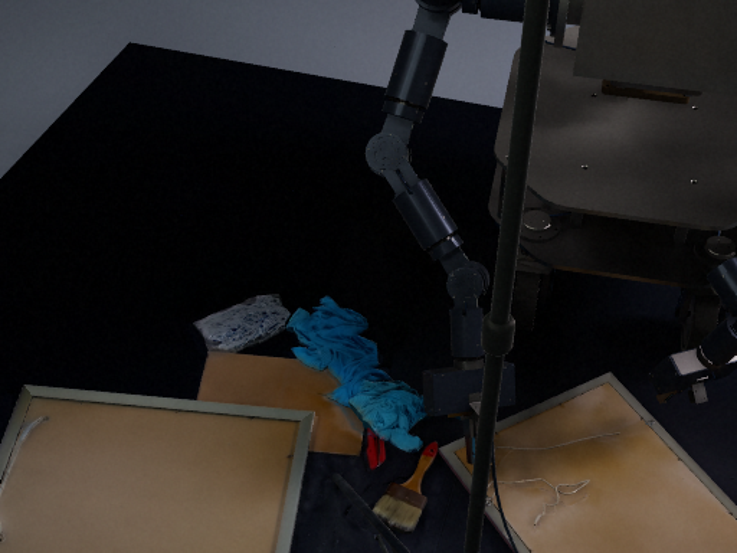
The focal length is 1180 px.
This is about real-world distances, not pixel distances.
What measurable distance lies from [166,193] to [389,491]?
0.971 metres

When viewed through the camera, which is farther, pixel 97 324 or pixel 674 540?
pixel 97 324

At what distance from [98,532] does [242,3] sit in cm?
173.6

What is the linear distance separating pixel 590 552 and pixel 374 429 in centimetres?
44.8

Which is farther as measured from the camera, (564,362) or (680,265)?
(564,362)

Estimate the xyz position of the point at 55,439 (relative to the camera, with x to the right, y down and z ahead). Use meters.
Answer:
(-0.578, 0.301, 2.174)

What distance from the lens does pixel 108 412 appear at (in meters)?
2.220

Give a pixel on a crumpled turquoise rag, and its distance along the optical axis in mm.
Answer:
(383,403), 2203 mm

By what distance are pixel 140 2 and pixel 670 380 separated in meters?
1.947

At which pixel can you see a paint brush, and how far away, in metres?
[400, 517], 2.048 metres

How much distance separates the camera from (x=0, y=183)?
8.909ft

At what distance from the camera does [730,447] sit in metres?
2.187

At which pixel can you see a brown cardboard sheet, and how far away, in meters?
(268, 392), 2.271 meters

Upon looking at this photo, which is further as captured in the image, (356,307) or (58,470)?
(356,307)

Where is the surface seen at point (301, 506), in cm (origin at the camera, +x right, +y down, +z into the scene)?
(-11.9, 40.7, 208.9)

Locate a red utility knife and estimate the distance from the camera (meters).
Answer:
(374, 461), 2.149 meters

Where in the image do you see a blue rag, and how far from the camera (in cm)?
(343, 339), 235.3 cm

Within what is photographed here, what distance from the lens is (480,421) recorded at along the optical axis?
1387mm

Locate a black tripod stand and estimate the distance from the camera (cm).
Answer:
(521,127), 109.9 cm

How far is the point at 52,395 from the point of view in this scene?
7.359 feet

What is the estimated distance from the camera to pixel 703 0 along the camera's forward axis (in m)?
1.903

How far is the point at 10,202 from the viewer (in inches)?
105.07

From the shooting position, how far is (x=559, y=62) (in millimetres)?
2386
